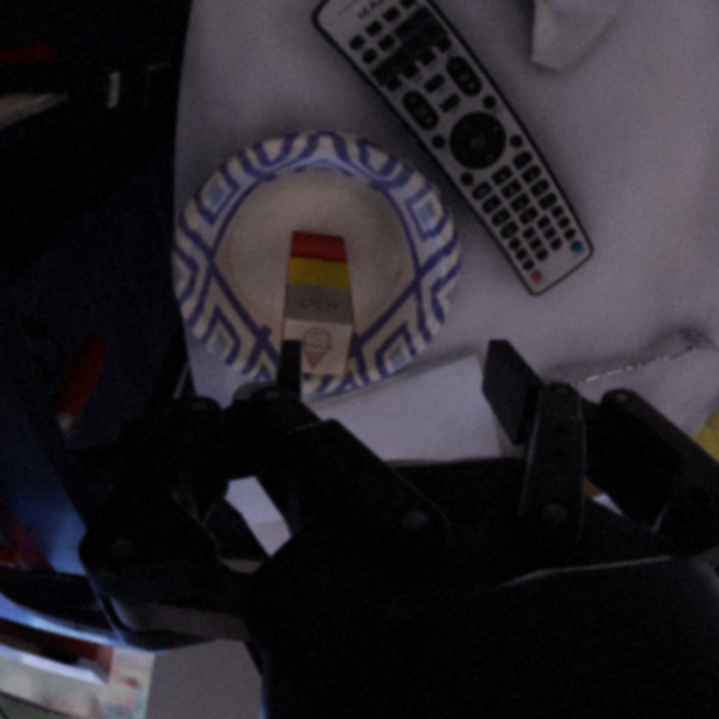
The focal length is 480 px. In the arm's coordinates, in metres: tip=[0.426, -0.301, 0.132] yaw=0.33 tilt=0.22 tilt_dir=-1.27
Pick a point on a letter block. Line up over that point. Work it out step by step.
Letter block: at (316, 321)
Where the gripper would land: (364, 231)
Offset right in the image ≈ -0.027 m
Offset up in the image ≈ -0.002 m
Image right, in the arm's axes = (cos(yaw), sin(yaw)) = (cos(0.33), sin(0.33)) = (0.946, 0.324)
Image up, in the arm's axes = (-sin(yaw), cos(yaw)) = (-0.324, 0.946)
Move = offset right * image right + offset up * image up = -0.027 * (0.946, 0.324) + (-0.002) * (-0.324, 0.946) = (-0.025, -0.011) m
Target = tip + move = (0.426, -0.301) + (-0.025, -0.011) = (0.401, -0.312) m
Length of the move = sqrt((-0.025)^2 + (-0.011)^2) = 0.027 m
Lined up already (within 0.02 m)? 0.027 >= 0.02, so no
